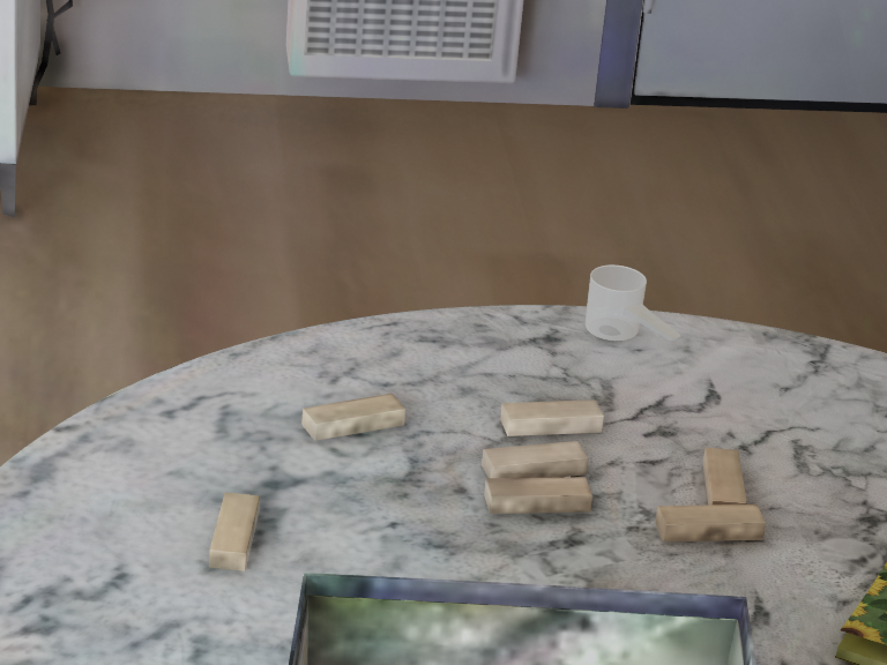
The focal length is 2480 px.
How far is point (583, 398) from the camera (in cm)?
195.0
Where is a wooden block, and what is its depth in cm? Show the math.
Position in the image: (375, 416)
Endpoints: (302, 425), (405, 407)
Apparent size = sqrt((405 - 302)**2 + (425 - 407)**2) = 105 px
Actual size ~ 7.9 cm
Depth = focal length * actual size / apparent size = 2480 * 7.9 / 105 = 186.6 cm
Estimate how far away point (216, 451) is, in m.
1.837
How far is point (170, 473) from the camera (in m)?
1.805
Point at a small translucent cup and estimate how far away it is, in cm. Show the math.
Position in the image: (608, 308)
Endpoints: (632, 269), (632, 336)
Apparent size = 336 - 269 = 67 px
Actual size ~ 5.7 cm
Depth = focal length * actual size / apparent size = 2480 * 5.7 / 67 = 211.0 cm
